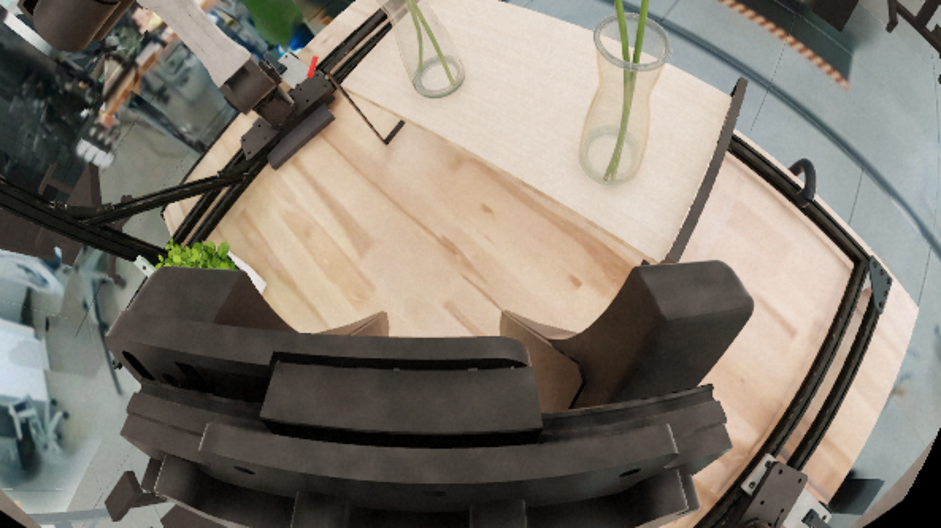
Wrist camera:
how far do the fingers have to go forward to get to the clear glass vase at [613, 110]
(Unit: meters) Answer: ~0.115 meters
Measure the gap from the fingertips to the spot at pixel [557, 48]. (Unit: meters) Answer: ~0.325 meters
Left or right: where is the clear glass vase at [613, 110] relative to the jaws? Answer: right
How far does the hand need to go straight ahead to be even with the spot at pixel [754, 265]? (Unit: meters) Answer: ~0.152 meters
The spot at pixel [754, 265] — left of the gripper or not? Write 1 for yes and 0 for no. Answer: 0
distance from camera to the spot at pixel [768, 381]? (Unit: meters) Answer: ~0.295 meters
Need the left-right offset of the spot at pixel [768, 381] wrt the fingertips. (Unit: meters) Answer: right: 0.396 meters
